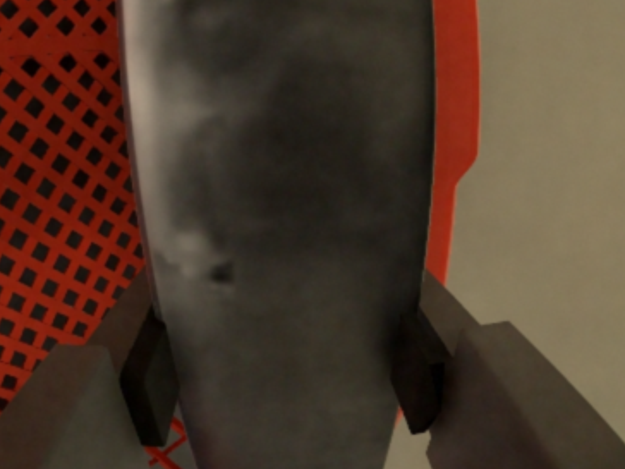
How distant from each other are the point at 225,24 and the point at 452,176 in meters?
0.106

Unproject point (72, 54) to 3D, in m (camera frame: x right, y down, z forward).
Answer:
(-0.069, -0.054, 0.092)

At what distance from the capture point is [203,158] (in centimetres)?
4.1

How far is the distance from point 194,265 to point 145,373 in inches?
0.56

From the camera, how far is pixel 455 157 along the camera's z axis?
0.123 meters

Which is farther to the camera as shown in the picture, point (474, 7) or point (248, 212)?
point (474, 7)

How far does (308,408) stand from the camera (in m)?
0.056

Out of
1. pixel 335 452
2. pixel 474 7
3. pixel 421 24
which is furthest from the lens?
pixel 474 7

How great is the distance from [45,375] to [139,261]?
105 mm

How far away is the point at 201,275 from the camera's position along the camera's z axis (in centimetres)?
4.6

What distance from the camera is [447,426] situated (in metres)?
0.041

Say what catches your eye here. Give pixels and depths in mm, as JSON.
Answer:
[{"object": "red basket", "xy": [0, 50], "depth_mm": 72}]

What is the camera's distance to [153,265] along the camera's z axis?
45 mm

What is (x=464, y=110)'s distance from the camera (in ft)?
0.383

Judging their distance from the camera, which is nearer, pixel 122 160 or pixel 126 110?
pixel 126 110

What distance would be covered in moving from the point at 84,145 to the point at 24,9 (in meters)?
0.046

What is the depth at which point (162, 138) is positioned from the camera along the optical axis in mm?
40

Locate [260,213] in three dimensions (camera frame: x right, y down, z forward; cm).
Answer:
(-0.6, -0.2, 4.4)
